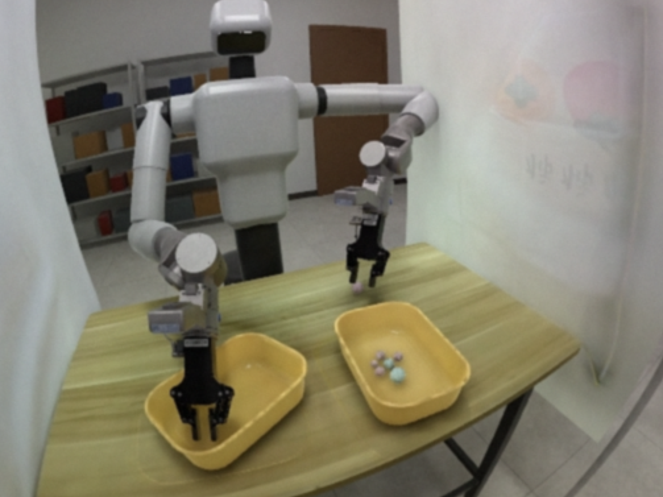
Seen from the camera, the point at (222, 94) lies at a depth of 71.8 centimetres.
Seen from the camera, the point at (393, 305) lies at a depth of 65.7 centimetres.
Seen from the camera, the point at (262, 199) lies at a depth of 87.4 centimetres.
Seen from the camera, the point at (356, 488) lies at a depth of 100.5 centimetres.
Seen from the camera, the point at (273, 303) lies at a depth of 79.3 centimetres.
